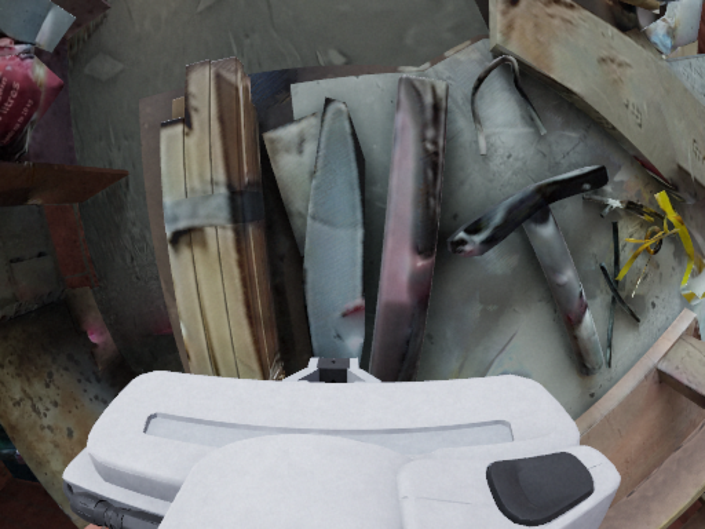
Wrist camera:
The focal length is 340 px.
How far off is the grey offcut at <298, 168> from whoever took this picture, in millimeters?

About 196 millimeters.

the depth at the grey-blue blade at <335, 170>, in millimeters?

About 192 millimeters.

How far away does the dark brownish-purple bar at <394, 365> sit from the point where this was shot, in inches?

About 8.0 inches.

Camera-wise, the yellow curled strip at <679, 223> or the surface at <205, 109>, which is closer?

The surface at <205, 109>.

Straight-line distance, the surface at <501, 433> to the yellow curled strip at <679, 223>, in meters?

About 0.255 meters.

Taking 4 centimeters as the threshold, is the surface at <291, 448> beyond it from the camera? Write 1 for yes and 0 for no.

1

